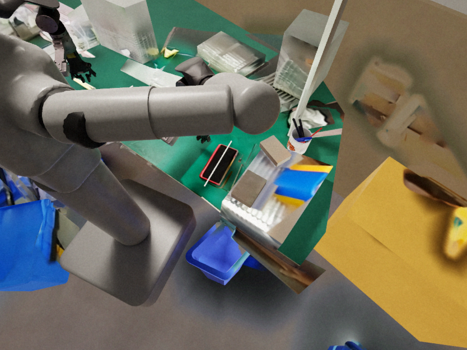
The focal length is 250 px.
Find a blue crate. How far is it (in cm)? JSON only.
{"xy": [32, 259], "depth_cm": 109.7}
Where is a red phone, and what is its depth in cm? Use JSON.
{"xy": [216, 174], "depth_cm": 90.6}
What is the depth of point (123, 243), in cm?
120.6
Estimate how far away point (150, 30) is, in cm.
112.4
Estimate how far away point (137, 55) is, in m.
1.175
